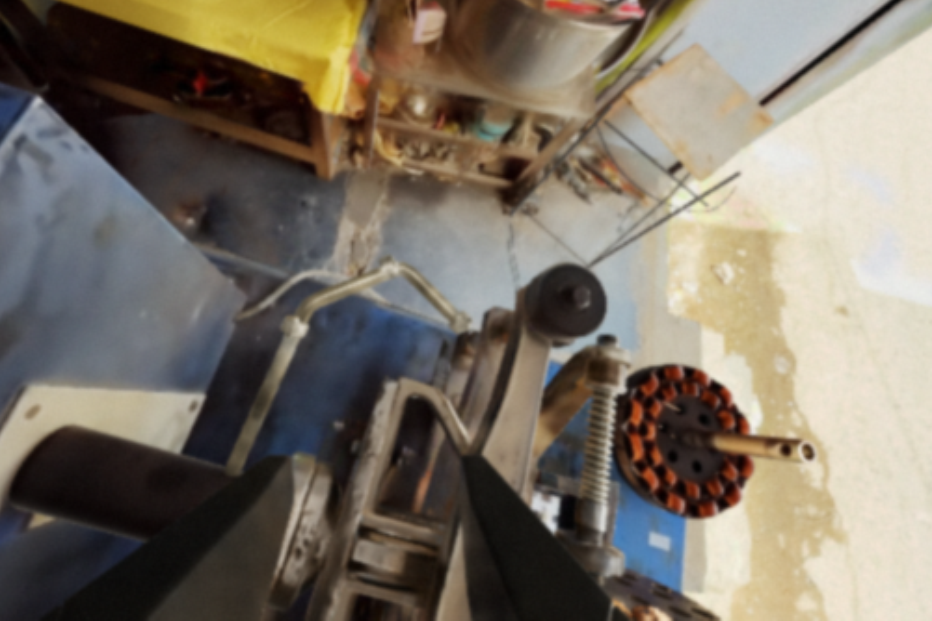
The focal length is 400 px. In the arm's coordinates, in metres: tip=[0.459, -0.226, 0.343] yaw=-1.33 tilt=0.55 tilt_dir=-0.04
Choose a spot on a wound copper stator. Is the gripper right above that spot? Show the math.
Wound copper stator: at (696, 462)
Going straight down, the gripper lands at: (357, 416)
Error right in the image ≈ 0.302 m
Error up in the image ≈ -0.038 m
Image right, in the arm's axes = (cos(yaw), sin(yaw)) = (cos(-1.33), sin(-1.33)) = (0.238, -0.971)
Image up, in the arm's axes = (-sin(yaw), cos(yaw)) = (0.971, 0.238)
Move = error right × image right + error up × image up = 0.302 × (0.238, -0.971) + (-0.038) × (0.971, 0.238) = (0.035, -0.302) m
Goal = tip + move = (0.459, -0.226) + (0.035, -0.302) = (0.494, -0.528) m
Length of the move = √(0.035² + (-0.302)²) = 0.304 m
Lined up (within 0.02 m)? 0.304 ≥ 0.02, so no
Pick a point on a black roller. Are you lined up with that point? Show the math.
Black roller: at (557, 317)
Going straight down, the gripper lands at: (357, 416)
Error right in the image ≈ 0.081 m
Error up in the image ≈ 0.050 m
Image right, in the arm's axes = (cos(yaw), sin(yaw)) = (cos(-1.33), sin(-1.33)) = (0.238, -0.971)
Image up, in the arm's axes = (-sin(yaw), cos(yaw)) = (0.971, 0.238)
Move = error right × image right + error up × image up = 0.081 × (0.238, -0.971) + 0.050 × (0.971, 0.238) = (0.068, -0.067) m
Goal = tip + move = (0.459, -0.226) + (0.068, -0.067) = (0.527, -0.293) m
Length of the move = √(0.068² + (-0.067)²) = 0.095 m
Lined up (within 0.02 m)? 0.095 ≥ 0.02, so no
